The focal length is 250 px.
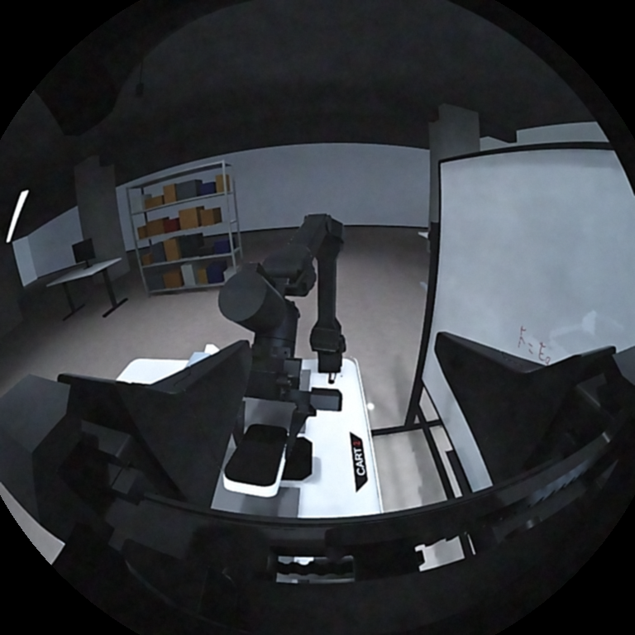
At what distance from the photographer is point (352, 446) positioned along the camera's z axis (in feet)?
1.546

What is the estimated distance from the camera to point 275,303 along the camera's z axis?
0.265 m

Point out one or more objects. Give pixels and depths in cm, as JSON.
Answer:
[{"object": "whiteboard eraser", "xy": [268, 445], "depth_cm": 28.1}]

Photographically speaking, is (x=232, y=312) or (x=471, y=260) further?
(x=471, y=260)

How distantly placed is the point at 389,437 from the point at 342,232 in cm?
117.9

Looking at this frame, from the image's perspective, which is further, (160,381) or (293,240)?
(293,240)

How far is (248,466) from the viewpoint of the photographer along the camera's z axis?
231mm

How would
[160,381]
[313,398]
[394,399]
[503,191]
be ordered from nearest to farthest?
[160,381], [313,398], [503,191], [394,399]

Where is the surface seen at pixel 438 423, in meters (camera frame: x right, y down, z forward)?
(0.685, 0.601, 1.218)

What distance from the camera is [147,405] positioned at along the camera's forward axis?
4.5 cm

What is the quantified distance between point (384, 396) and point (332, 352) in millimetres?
1060

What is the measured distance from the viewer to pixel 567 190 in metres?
0.225

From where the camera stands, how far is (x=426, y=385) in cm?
98.7

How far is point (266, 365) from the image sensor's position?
10.32 inches

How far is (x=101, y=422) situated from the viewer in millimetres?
41

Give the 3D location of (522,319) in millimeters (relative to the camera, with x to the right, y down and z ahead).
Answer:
(432, 4, 404)

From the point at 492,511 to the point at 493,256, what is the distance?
638mm

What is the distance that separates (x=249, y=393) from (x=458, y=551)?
3.946ft
